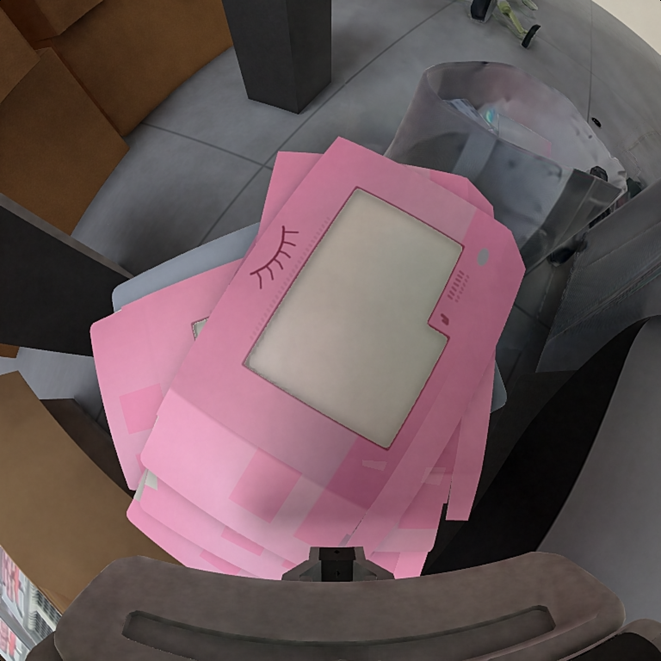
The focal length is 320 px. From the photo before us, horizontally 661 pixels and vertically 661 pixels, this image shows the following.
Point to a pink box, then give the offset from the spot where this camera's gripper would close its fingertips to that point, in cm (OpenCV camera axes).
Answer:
(422,523), offset (6.3, 1.4, 4.8)

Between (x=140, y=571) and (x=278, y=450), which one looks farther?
(x=278, y=450)

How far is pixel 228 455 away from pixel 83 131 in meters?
0.70

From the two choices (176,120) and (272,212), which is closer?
(272,212)

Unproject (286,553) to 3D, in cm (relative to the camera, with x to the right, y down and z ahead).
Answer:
(-3.1, 15.9, 18.9)

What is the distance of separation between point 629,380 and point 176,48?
991mm

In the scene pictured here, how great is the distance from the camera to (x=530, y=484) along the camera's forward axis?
0.19 m

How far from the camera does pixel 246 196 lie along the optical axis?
1.817 feet

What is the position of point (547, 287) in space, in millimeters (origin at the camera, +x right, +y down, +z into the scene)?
(427, -84, 530)

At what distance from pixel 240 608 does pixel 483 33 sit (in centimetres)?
136.3

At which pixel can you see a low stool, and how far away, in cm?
[125, 293], 25.0 cm

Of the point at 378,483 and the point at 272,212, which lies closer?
the point at 378,483

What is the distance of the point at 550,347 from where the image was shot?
0.35 m

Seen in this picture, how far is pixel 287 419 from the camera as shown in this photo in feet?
0.67

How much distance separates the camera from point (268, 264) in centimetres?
21.8

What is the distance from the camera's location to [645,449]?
110mm

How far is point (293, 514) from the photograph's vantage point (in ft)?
0.64

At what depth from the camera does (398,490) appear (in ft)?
0.65

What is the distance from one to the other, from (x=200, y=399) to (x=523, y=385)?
37.0 centimetres
